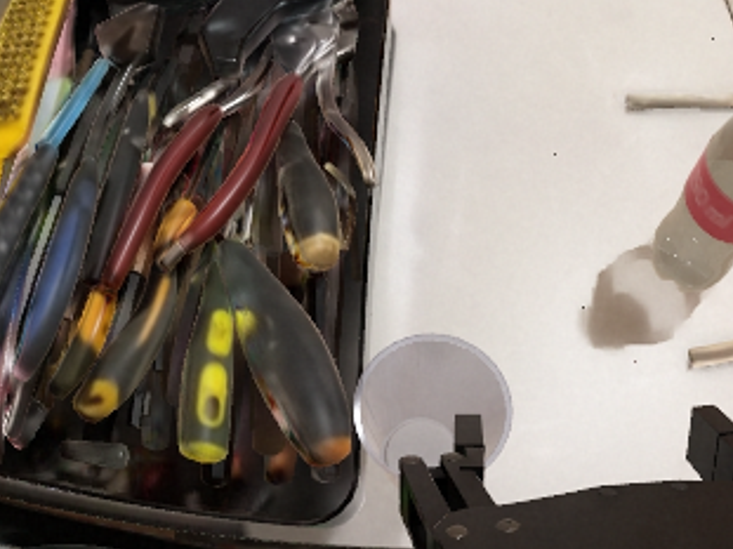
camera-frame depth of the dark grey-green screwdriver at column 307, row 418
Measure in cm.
roughly 25.4 centimeters

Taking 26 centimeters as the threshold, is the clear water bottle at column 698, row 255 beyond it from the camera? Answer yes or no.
yes

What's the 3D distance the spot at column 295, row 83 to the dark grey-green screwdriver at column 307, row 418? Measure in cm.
roughly 18.4 centimeters

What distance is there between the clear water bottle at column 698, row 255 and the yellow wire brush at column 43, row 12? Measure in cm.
roughly 41.2 centimeters

